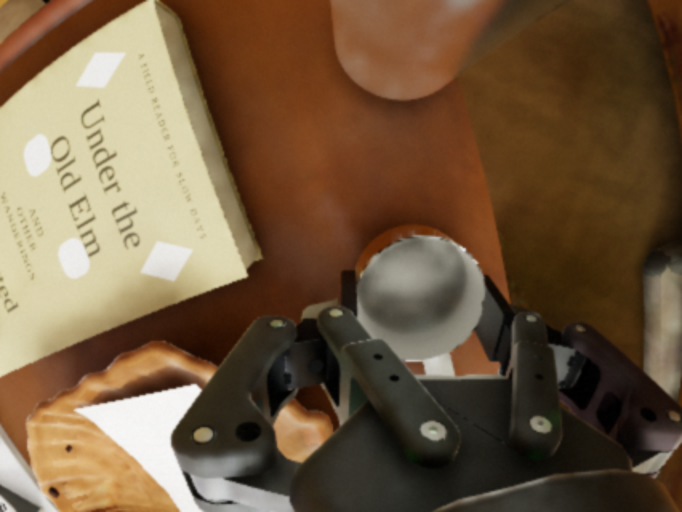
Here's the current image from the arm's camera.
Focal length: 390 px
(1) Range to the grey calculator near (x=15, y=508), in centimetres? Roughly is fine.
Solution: Approximately 22 cm.
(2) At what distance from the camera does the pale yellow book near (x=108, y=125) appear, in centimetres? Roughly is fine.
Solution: Approximately 15 cm.
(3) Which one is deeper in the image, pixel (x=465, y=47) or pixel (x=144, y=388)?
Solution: Pixel (x=144, y=388).
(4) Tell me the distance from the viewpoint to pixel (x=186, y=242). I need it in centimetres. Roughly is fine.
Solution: Approximately 16 cm.
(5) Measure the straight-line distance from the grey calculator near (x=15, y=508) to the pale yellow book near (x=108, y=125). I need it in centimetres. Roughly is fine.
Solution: Approximately 36 cm.
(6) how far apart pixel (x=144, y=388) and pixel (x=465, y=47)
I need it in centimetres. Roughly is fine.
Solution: Approximately 20 cm.
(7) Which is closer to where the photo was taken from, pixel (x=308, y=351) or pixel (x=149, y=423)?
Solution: Pixel (x=308, y=351).
